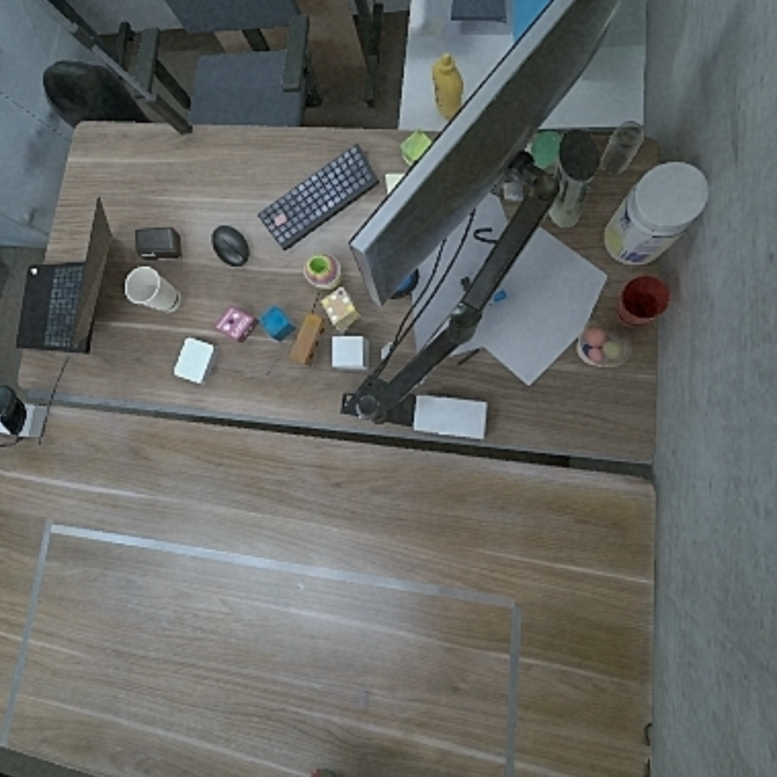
how wide the white tub at [638, 240] is? (Unit: cm)
Answer:
~11.9 centimeters
From where this photo was taken, how far away is the white paper cup at [150, 285]? (Unit: cm)
Answer:
~121.2 centimeters
How long is the white tub at [638, 240] in actual size? (Unit: cm)
Answer:
~21.9 centimeters
What distance is the black laptop at [52, 322] from the camera at? (Unit: cm)
Answer:
~128.5 centimeters
Kindly provide the distance between the yellow bottle at [441, 74] and the white paper cup at [150, 285]. (Unit: cm)
Answer:
~83.7 centimeters
